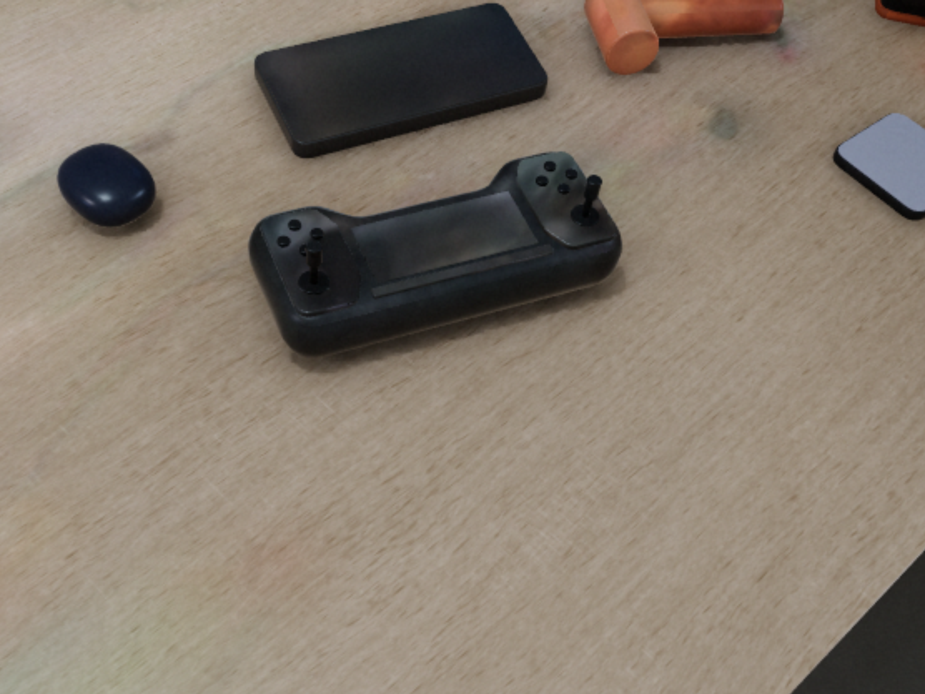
In the real world, the longest dimension of the power bank at (438,89) is about 7 inches.
In the real world, the longest dimension of the handheld controller at (528,253) is about 8 inches.
Edge to edge, the earbud case at (112,187) spans 2 inches.
The physical width of the handheld controller at (528,253) comes out to 3 inches.
